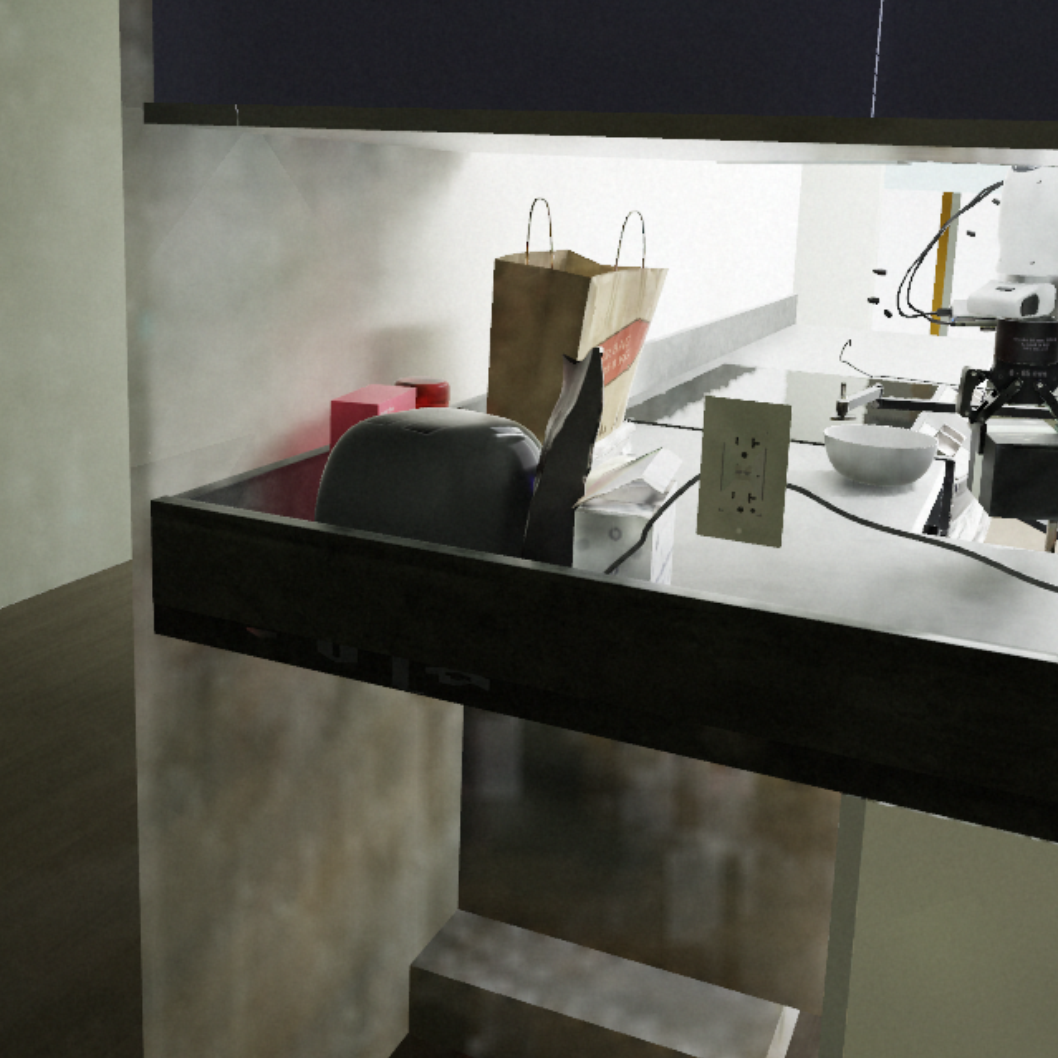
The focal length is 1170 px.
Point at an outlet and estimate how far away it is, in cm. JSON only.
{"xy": [727, 495], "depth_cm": 91.6}
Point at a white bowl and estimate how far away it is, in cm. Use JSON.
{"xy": [878, 466], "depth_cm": 170.1}
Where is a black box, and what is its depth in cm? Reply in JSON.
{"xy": [1037, 452], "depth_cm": 132.4}
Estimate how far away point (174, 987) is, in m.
1.254
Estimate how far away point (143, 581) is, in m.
1.143
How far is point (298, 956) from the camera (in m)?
1.477
